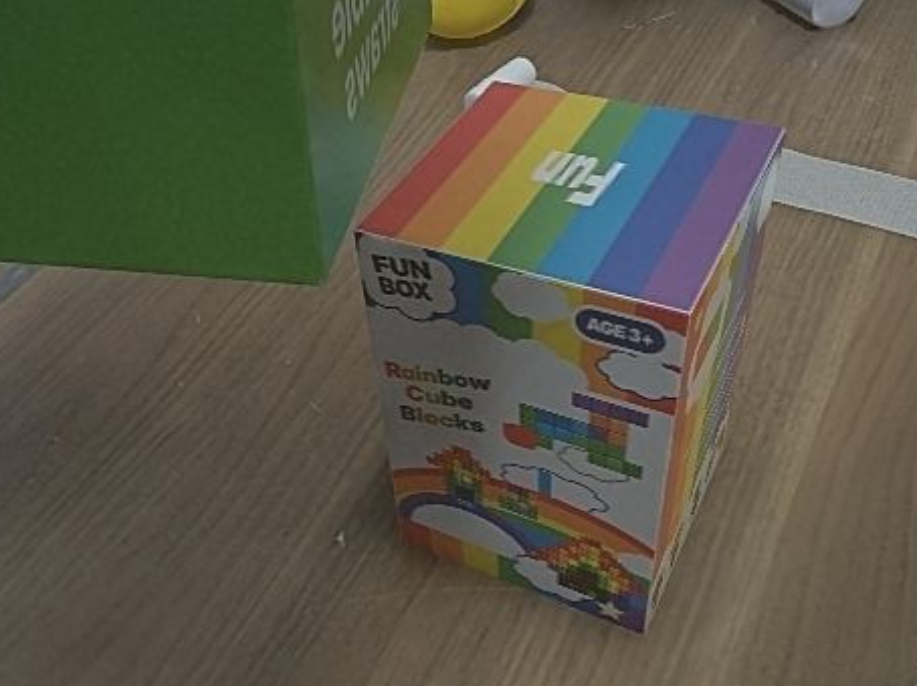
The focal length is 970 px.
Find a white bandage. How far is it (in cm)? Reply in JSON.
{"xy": [829, 182], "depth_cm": 45.4}
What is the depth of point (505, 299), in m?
0.231
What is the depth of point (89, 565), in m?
0.336
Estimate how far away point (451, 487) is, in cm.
29.4
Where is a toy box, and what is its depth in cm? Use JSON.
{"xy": [524, 255], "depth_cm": 22.7}
